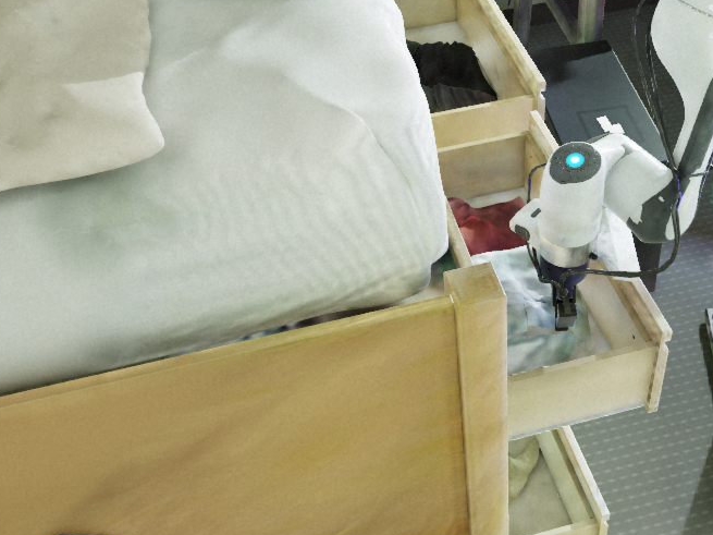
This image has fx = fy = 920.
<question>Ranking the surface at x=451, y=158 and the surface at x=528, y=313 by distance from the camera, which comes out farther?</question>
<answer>surface at x=451, y=158</answer>
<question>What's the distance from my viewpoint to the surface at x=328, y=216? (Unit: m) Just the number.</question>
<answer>1.10</answer>
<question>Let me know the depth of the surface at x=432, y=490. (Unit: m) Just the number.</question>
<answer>1.35</answer>
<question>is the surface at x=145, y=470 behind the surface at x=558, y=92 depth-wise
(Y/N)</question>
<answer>N</answer>
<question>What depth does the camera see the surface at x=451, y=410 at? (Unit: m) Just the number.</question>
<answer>1.22</answer>
